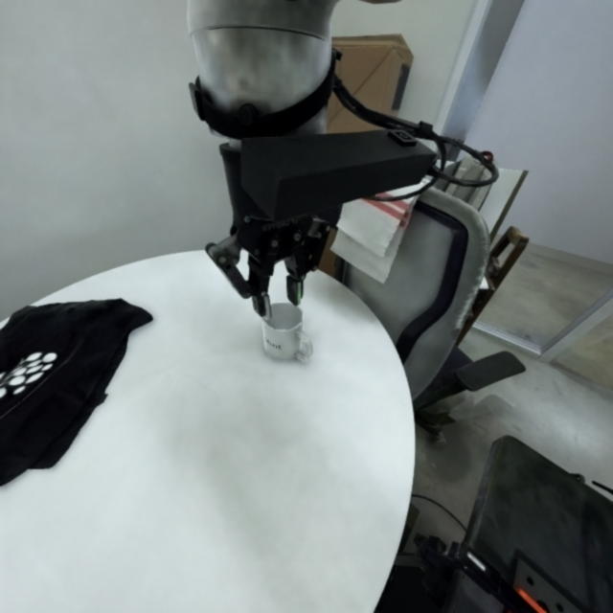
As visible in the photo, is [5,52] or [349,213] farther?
[5,52]

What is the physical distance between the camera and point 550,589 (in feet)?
0.808

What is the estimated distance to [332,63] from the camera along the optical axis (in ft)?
0.495

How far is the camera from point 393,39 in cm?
89.1

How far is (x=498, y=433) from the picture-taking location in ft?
3.688

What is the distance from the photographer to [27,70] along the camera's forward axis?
0.573m

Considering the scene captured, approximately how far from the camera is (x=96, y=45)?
64.2cm

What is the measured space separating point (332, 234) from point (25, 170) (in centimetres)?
121.4

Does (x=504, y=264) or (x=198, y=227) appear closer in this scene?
(x=504, y=264)

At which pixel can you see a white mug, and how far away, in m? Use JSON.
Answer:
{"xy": [288, 336], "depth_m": 0.443}

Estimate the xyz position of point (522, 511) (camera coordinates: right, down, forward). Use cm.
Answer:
(28.0, 26.6, 30.0)

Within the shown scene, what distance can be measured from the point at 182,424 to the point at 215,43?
45.9 cm

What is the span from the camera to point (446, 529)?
0.861 meters

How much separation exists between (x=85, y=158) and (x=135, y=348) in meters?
0.674

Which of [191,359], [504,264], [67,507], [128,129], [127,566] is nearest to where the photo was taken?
[127,566]

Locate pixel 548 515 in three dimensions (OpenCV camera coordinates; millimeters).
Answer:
(312, 270, 299)

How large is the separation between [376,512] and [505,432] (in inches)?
48.61

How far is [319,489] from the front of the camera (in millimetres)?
335
